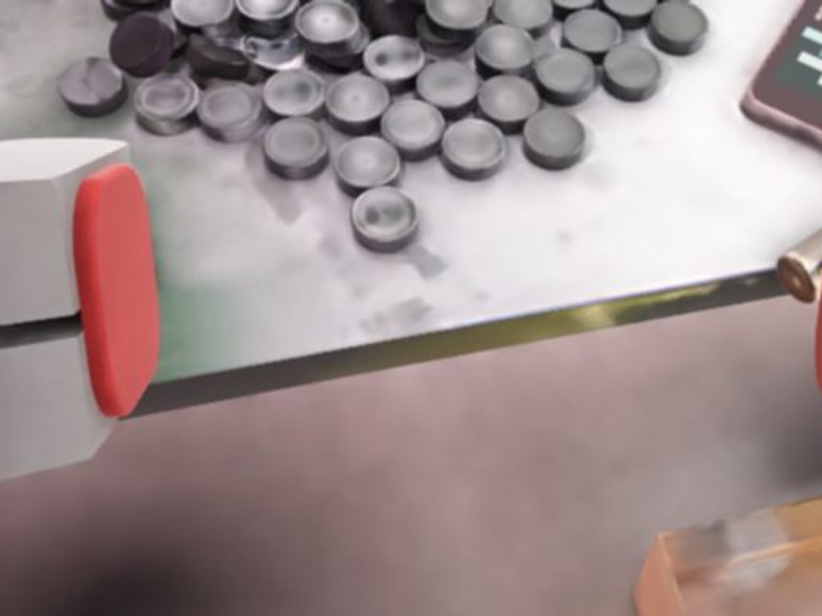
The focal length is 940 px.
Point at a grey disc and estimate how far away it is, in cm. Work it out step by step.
Position in the image: (230, 115)
Opposite edges: (199, 122), (260, 101)
Size in pixels = sqrt((260 - 199)^2 + (122 - 101)^2) = 65 px
Real size ≈ 3.3 cm
Distance from the camera = focal length * real size / size in pixels = 940 * 3.3 / 65 = 47.7 cm
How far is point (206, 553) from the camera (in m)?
1.09
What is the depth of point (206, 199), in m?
0.48
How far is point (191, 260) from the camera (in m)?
0.46
